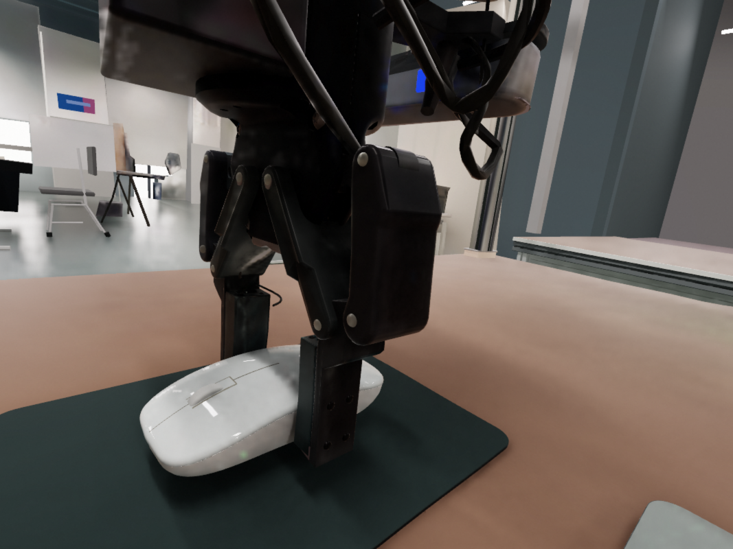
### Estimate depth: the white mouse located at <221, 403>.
About 15.4 centimetres

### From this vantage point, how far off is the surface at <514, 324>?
About 41.3 centimetres

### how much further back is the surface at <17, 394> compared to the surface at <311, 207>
About 7.2 centimetres

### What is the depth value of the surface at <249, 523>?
About 14.2 centimetres

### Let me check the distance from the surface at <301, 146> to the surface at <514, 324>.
About 34.8 centimetres

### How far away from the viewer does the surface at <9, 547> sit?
About 12.6 centimetres

